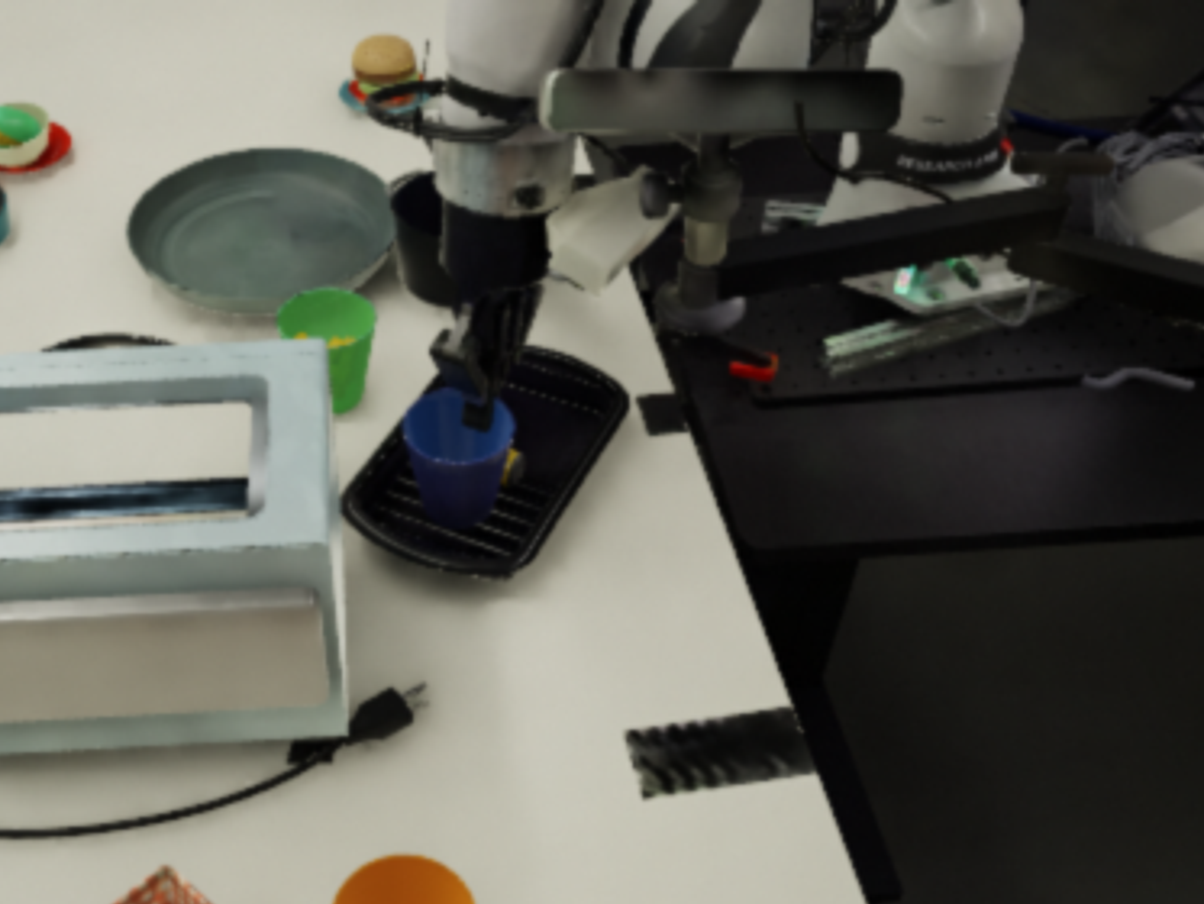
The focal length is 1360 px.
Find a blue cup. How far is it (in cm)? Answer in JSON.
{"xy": [456, 479], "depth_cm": 93.5}
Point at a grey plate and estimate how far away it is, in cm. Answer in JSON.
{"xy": [301, 211], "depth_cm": 131.0}
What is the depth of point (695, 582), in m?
0.972
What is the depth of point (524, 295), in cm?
93.0
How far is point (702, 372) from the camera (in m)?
1.204
